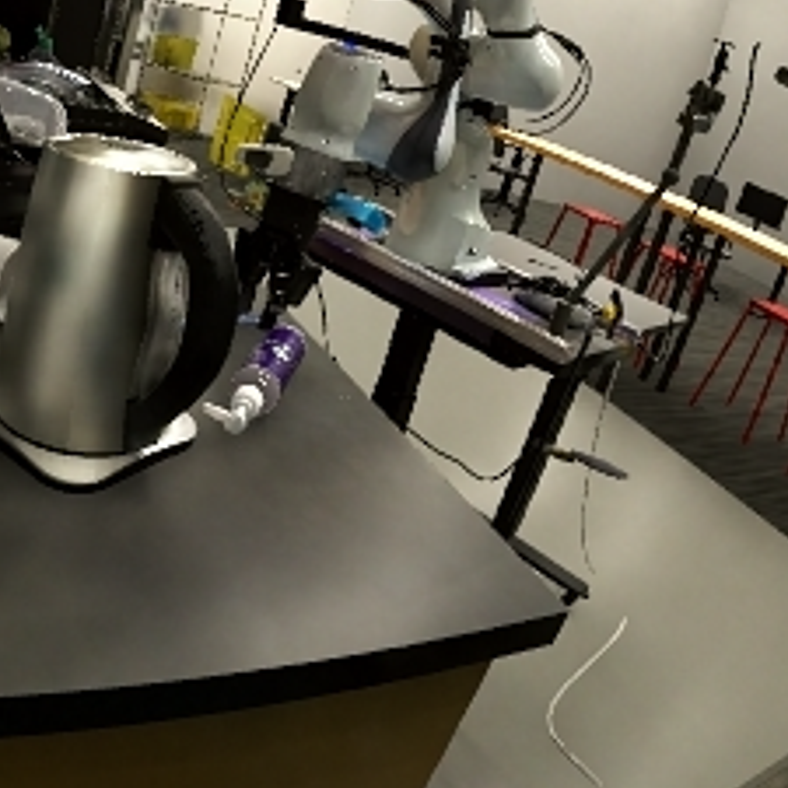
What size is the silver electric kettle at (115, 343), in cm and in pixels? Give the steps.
Actual size ≈ 23.7 cm
Edge pixels: (92, 458), (155, 147)
Size in pixels = √((155 − 92)² + (458 − 147)²) = 317 px
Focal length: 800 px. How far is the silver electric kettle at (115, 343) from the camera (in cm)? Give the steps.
Distance = focal length × actual size / size in pixels = 800 × 23.7 / 317 = 59.8 cm
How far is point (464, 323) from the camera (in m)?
1.176
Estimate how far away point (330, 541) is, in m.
0.606
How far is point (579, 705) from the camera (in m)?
1.732
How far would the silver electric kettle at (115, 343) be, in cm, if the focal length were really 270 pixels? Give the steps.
Distance = focal length × actual size / size in pixels = 270 × 23.7 / 317 = 20.2 cm
